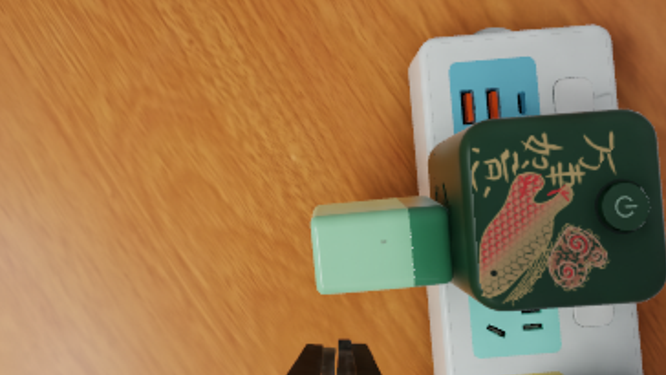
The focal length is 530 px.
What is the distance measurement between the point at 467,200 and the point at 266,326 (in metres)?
0.122

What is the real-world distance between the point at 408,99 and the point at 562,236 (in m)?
0.108

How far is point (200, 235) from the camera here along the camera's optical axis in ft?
0.778

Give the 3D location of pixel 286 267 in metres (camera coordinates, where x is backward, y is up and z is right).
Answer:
(-0.238, -0.037, -0.021)

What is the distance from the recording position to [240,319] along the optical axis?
0.776 ft

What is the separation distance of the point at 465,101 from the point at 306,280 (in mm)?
104

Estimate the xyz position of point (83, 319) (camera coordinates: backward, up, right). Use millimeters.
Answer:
(-235, -60, -113)

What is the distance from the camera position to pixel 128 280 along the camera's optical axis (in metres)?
0.236

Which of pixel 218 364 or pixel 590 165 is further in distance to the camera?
pixel 218 364

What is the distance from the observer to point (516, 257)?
15.4 cm

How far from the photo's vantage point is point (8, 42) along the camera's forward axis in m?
0.238

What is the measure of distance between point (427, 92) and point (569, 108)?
5.7 cm

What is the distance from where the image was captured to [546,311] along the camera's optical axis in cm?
21.0

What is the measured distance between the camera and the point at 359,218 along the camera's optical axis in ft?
0.559

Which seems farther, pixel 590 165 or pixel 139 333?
pixel 139 333

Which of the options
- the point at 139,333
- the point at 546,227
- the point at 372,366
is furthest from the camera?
the point at 139,333

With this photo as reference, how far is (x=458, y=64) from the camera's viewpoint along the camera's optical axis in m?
0.213
